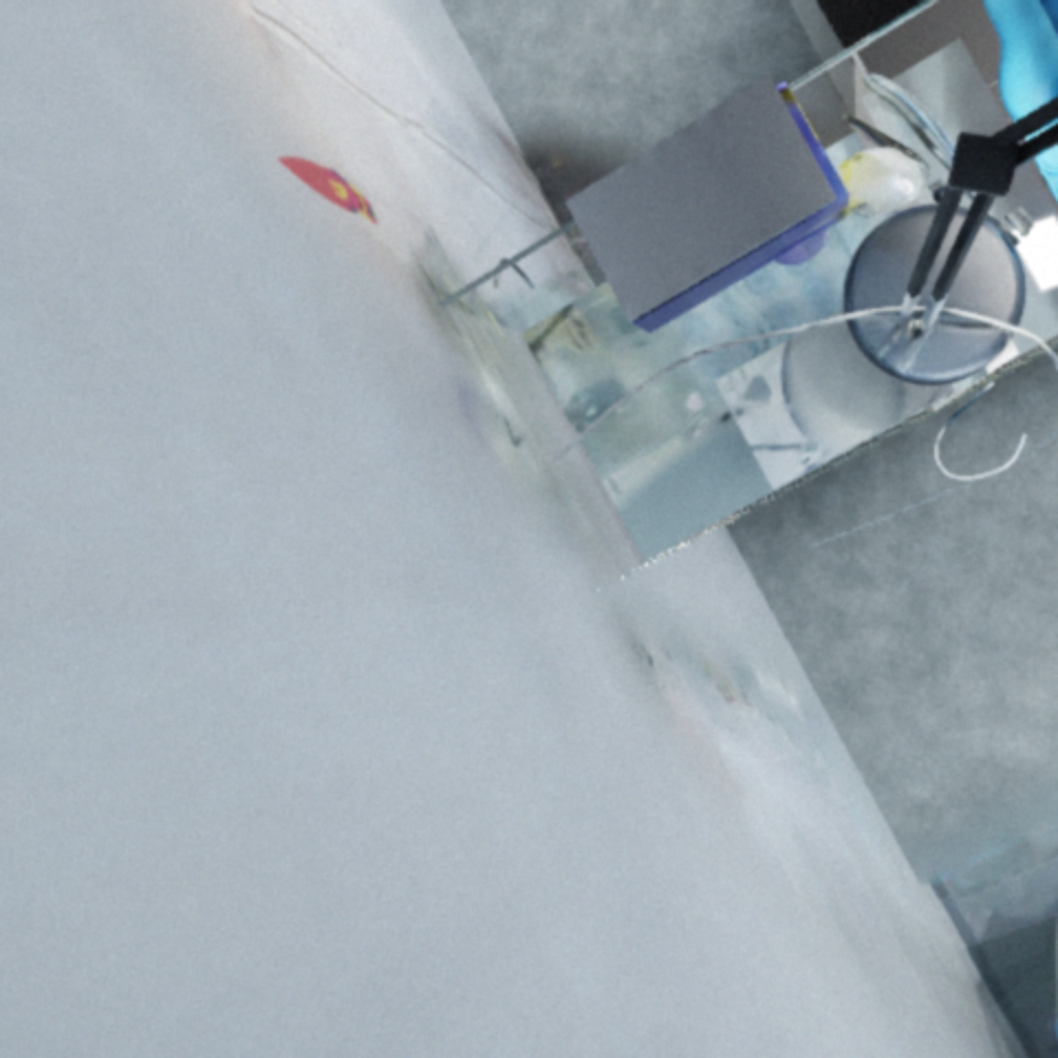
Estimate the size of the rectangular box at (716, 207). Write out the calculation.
True span ≈ 19.9 cm
Edge pixels: (603, 273), (822, 147)
Apparent span = √((822 - 603)² + (273 - 147)²) = 253 px
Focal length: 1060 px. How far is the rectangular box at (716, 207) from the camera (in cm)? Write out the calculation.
Distance from the camera = focal length × true span / apparent span = 1060 × 19.9 / 253 = 83.4 cm
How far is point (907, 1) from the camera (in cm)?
167.1
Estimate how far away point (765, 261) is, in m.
0.90
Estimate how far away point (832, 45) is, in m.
1.77
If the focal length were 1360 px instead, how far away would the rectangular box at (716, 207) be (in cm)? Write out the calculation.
Distance from the camera = focal length × true span / apparent span = 1360 × 19.9 / 253 = 107.0 cm
